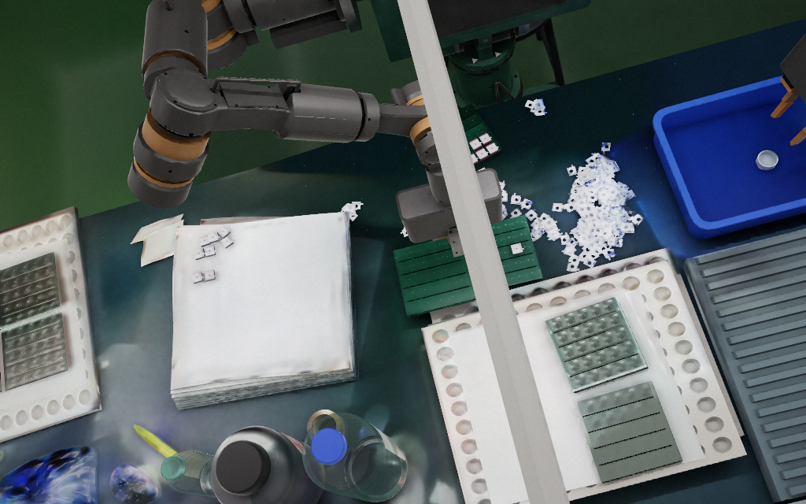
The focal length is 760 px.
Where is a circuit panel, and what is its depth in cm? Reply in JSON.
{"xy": [12, 355], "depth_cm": 134.4}
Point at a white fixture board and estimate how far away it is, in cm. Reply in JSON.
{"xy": [694, 409], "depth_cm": 109.6}
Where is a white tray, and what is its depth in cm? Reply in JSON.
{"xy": [38, 402], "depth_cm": 130.7}
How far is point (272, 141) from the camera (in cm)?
233.9
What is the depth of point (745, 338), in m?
1.121
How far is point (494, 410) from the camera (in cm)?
114.2
